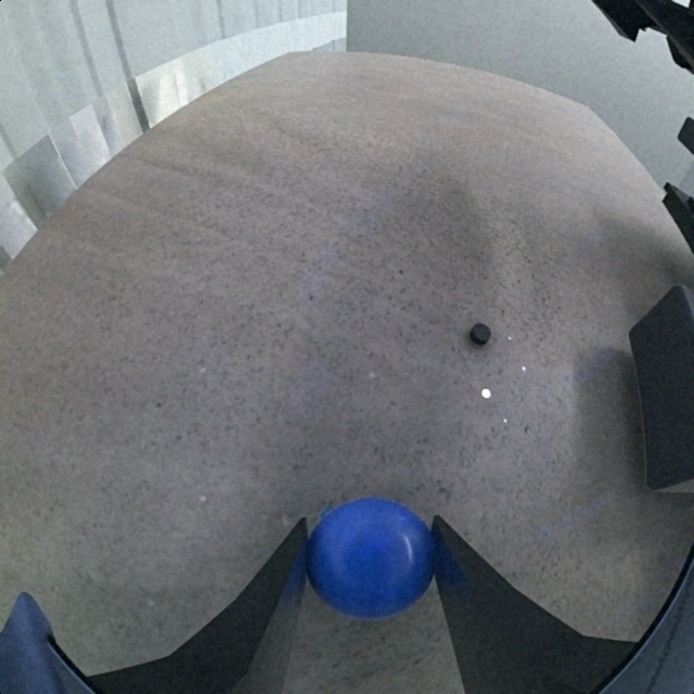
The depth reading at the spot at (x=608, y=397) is 199 mm.
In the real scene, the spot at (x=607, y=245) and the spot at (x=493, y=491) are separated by 311 mm, point to point.
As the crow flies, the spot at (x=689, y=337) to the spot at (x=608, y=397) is 81 mm.
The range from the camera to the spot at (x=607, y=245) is 289 mm.
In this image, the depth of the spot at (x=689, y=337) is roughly 133 mm.
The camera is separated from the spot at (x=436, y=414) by 196 mm.
